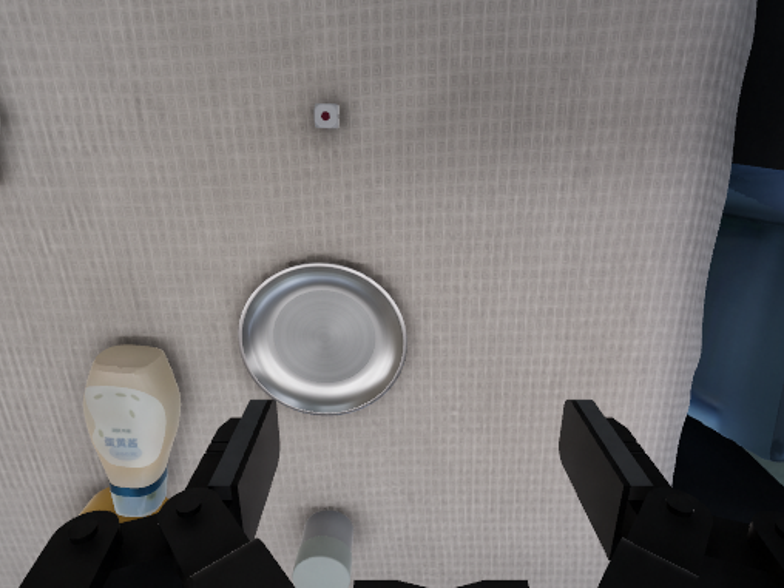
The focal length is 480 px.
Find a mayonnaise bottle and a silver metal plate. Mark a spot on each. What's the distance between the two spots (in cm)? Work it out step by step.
Mayonnaise bottle: at (130, 446), depth ≈ 39.3 cm
Silver metal plate: at (354, 337), depth ≈ 40.8 cm
Gap in the image plane ≈ 20.1 cm
Depth gap = 40.8 - 39.3 = 1.5 cm
Distance = √(gap in the image plane² + depth gap²) = √(20.1² + 1.5²) = 20.2 cm
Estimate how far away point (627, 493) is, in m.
0.107
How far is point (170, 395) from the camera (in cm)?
39.8
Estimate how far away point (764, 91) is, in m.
0.382
